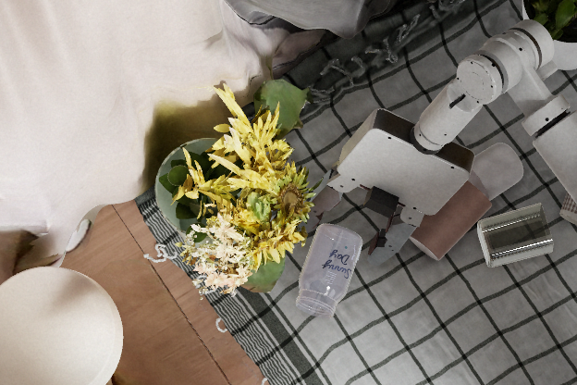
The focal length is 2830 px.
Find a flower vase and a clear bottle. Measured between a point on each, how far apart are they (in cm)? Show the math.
Flower vase: pixel (196, 184), depth: about 386.2 cm
Clear bottle: pixel (329, 254), depth: about 401.9 cm
Difference in the image plane: about 21.0 cm
Depth difference = 401.9 - 386.2 = 15.7 cm
Straight-line distance = sqrt(difference in the image plane^2 + depth difference^2) = sqrt(21.0^2 + 15.7^2) = 26.2 cm
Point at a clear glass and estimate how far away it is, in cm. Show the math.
Location: (507, 245)
Opposite edges: (481, 246), (548, 226)
Apparent size = sqrt((548 - 481)^2 + (246 - 226)^2) = 70 px
Real size: about 10.0 cm
Distance = focal length * real size / apparent size = 2830 * 10.0 / 70 = 404.3 cm
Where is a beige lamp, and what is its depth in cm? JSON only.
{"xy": [60, 348], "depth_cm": 377.8}
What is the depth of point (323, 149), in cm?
414.0
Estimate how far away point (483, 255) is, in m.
4.081
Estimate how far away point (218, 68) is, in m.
3.851
